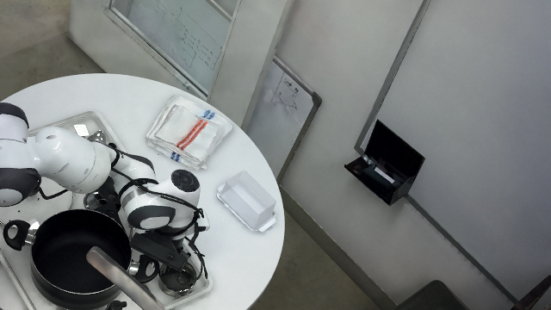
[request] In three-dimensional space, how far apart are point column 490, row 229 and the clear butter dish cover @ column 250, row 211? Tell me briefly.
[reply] ~0.77 m
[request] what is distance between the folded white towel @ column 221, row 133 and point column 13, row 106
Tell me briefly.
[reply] Around 0.93 m, point to point.
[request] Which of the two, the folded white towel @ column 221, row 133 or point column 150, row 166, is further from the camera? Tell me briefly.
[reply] Looks like the folded white towel @ column 221, row 133.
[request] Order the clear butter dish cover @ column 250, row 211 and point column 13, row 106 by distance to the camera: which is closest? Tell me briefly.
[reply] That's point column 13, row 106.
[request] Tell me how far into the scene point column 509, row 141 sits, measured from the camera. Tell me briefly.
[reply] Somewhere near 2.72 m.
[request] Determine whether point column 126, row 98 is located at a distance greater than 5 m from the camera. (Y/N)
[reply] N.
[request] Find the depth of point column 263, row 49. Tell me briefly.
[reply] It's 3.14 m away.
